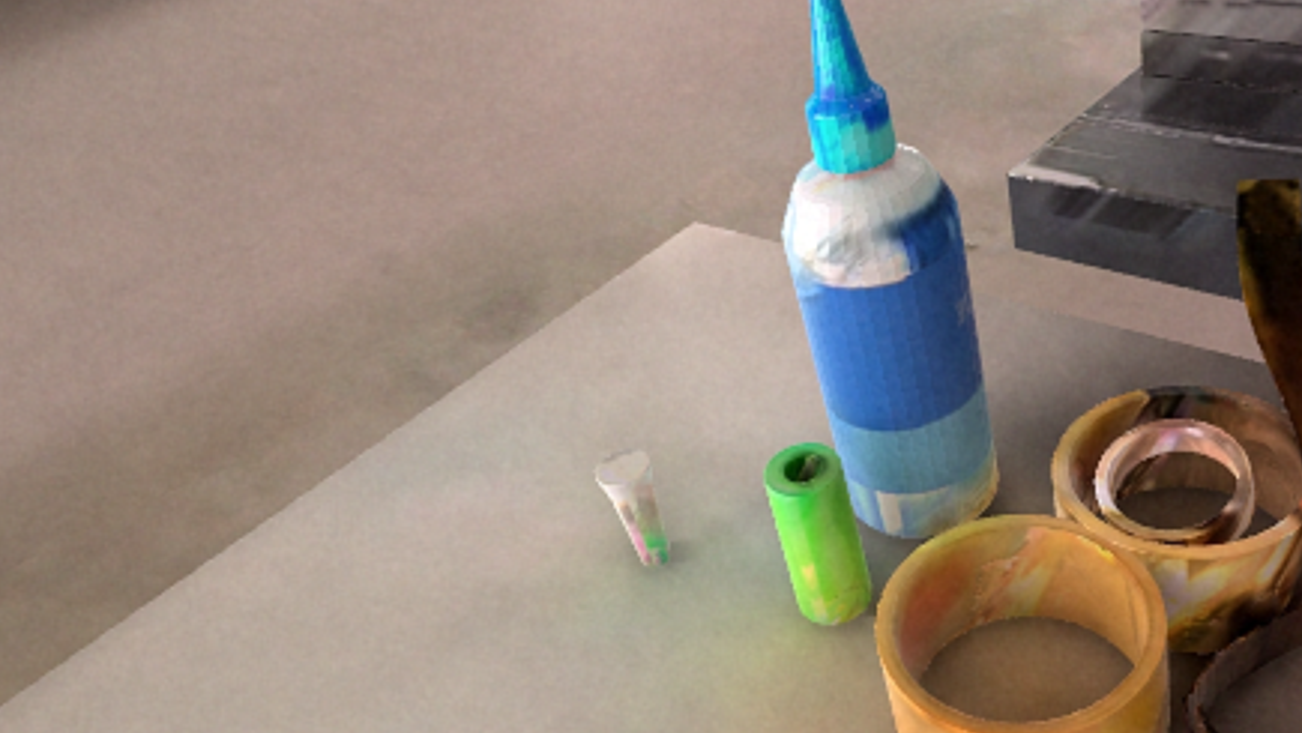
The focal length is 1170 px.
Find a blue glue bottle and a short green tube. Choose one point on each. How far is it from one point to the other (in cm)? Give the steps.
Blue glue bottle: pixel (920, 354), depth ≈ 39.7 cm
Short green tube: pixel (827, 575), depth ≈ 41.0 cm
Difference across the image ≈ 8.3 cm
Depth difference = 41.0 - 39.7 = 1.3 cm
Distance = √(difference across the image² + depth difference²) = √(8.3² + 1.3²) = 8.4 cm
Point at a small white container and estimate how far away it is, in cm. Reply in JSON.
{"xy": [639, 519], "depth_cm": 45.1}
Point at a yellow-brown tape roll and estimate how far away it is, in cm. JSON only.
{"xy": [1201, 569], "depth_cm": 35.9}
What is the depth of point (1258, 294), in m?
0.389
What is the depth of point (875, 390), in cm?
40.6
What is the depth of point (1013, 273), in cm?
190.5
